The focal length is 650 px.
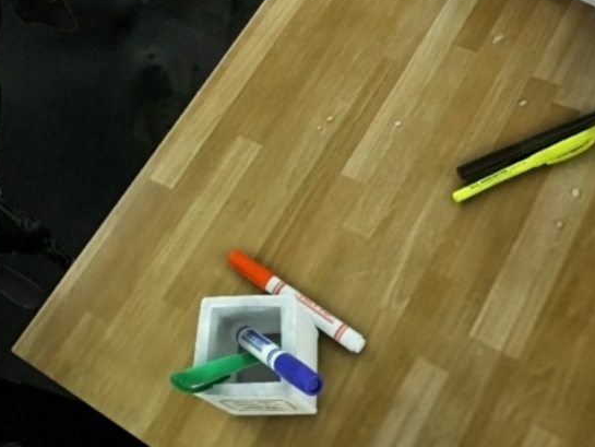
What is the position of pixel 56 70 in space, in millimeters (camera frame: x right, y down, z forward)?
(-627, -398, 1721)

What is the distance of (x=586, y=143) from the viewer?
0.543m

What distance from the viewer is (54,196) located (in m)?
1.562

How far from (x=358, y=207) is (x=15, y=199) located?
4.073 ft

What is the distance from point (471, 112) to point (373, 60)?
0.109m

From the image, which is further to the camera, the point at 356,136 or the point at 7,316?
the point at 7,316

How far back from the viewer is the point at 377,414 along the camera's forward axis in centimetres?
49.7

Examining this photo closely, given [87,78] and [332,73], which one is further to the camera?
[87,78]

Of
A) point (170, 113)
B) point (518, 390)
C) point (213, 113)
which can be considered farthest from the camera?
point (170, 113)

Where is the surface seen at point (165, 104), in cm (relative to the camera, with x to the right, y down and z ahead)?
(-32.3, -29.1, 161.2)

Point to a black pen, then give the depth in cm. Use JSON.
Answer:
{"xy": [482, 172], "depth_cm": 55.3}

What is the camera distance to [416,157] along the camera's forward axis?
1.897 ft

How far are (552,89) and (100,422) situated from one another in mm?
830

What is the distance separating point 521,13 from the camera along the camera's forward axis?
61.9cm

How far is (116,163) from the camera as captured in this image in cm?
156.7

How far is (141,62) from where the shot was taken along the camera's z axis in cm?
167.9

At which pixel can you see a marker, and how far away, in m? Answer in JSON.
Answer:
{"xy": [273, 285], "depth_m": 0.539}

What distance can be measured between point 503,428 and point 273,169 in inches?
11.48

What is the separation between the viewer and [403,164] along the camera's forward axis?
0.578 m
